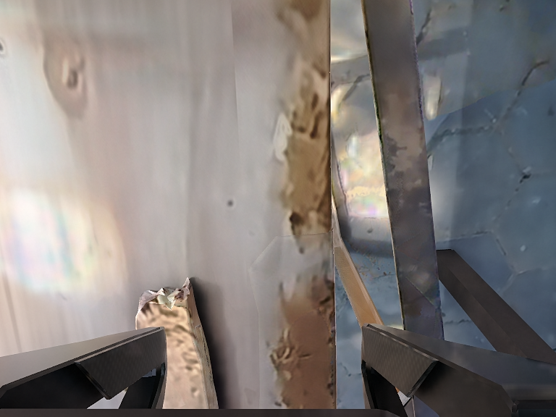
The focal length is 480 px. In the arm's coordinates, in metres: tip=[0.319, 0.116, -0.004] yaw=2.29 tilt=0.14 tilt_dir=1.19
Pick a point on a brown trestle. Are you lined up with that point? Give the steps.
Brown trestle: at (413, 239)
Spot straight below the gripper: (260, 266)
Gap right in the image ≈ 0.113 m
Gap up in the image ≈ -0.051 m (as if seen from straight overhead; perspective puts the point's pixel above the landing spot)
Image right, in the arm's axes = (cos(yaw), sin(yaw)) = (cos(2.29), sin(2.29)) = (-0.659, 0.752)
Image up, in the arm's axes = (-sin(yaw), cos(yaw)) = (-0.752, -0.659)
Move = gap right · image right + gap up · image up = 0.113 · (-0.659, 0.752) + (-0.051) · (-0.752, -0.659) = (-0.036, 0.119) m
Target = tip + move = (0.319, 0.116) + (-0.036, 0.119) = (0.283, 0.235) m
Distance to move = √((-0.036)² + 0.119²) = 0.124 m
Lined up (within 0.02 m)? 0.124 ≥ 0.02, so no
